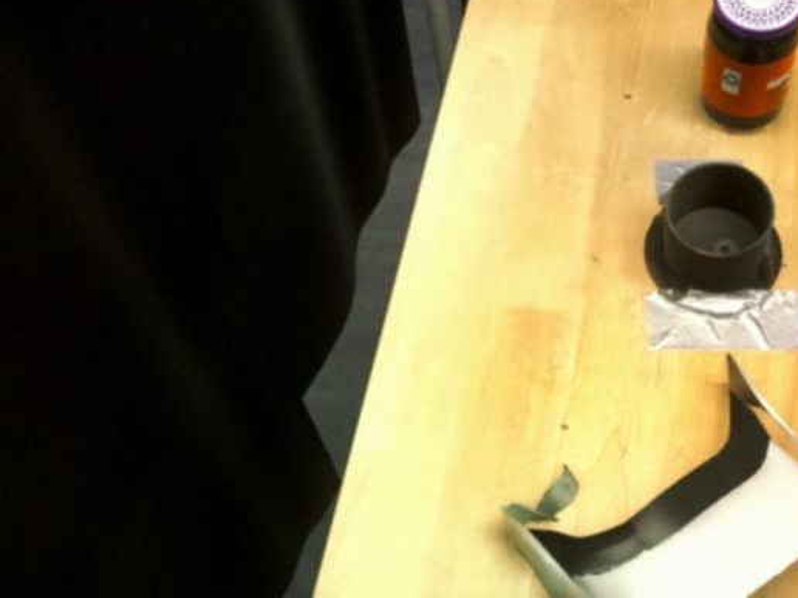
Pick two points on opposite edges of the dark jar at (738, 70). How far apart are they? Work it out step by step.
True size ≈ 7.0 cm
Opposite edges: (700, 65), (791, 78)
Apparent size = √((791 − 700)² + (78 − 65)²) = 92 px
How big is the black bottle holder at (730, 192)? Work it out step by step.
True size ≈ 9.9 cm
Opposite edges: (703, 163), (719, 295)
Apparent size = √((719 − 703)² + (295 − 163)²) = 133 px
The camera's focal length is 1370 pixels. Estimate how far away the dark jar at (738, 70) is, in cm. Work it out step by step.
Depth = focal length × true size / apparent size = 1370 × 7.0 / 92 = 104.2 cm
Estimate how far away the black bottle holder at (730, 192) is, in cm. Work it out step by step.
Depth = focal length × true size / apparent size = 1370 × 9.9 / 133 = 102.0 cm
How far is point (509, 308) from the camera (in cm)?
104.1
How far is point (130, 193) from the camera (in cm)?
110.8
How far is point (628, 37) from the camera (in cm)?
114.7
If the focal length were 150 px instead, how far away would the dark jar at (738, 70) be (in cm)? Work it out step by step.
Depth = focal length × true size / apparent size = 150 × 7.0 / 92 = 11.4 cm
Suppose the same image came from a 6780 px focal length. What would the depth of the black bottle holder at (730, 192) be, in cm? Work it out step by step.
Depth = focal length × true size / apparent size = 6780 × 9.9 / 133 = 504.7 cm
